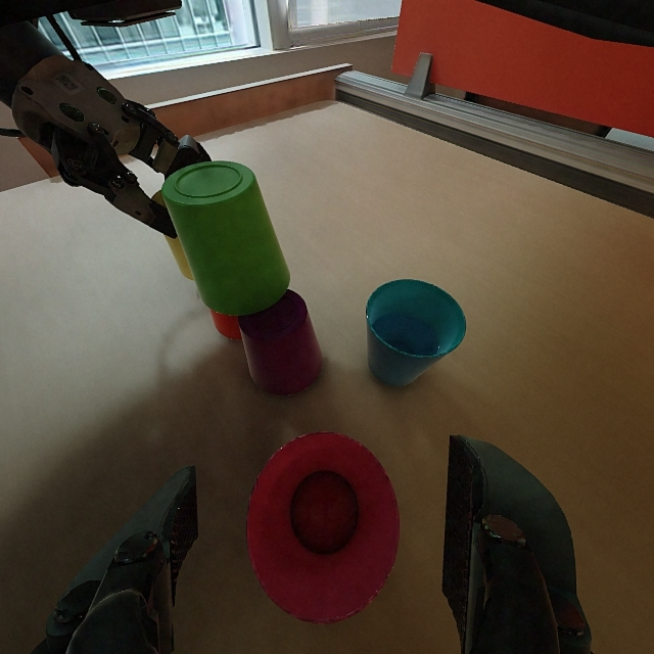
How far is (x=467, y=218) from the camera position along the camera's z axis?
0.408m

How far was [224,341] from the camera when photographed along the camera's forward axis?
0.911ft

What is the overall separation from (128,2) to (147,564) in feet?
0.846

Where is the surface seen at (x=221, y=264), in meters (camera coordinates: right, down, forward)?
(-0.066, -0.039, 0.160)

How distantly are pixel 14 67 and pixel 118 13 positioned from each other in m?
0.096

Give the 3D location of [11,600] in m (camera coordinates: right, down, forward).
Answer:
(-0.204, 0.177, 0.166)

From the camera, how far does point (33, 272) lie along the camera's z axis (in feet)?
1.114

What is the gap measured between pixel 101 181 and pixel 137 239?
20.5 cm

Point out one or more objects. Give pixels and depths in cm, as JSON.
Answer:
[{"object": "pinkish-red plastic cup", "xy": [298, 520], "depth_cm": 18.7}, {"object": "purple plastic cup", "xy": [266, 340], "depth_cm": 18.3}, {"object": "blue plastic cup", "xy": [405, 313], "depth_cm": 24.4}, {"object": "green plastic cup", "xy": [241, 273], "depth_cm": 16.8}]

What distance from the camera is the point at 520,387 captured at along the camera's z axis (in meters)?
0.248

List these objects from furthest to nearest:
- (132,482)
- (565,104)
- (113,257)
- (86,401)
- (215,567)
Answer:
1. (565,104)
2. (113,257)
3. (86,401)
4. (132,482)
5. (215,567)

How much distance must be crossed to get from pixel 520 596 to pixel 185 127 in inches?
32.48

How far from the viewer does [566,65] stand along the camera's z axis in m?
0.427

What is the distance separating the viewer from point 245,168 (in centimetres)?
15.7

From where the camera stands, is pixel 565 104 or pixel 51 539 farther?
pixel 565 104

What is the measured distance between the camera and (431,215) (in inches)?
16.28

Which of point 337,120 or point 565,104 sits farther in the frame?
point 337,120

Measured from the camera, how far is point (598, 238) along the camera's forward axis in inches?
14.90
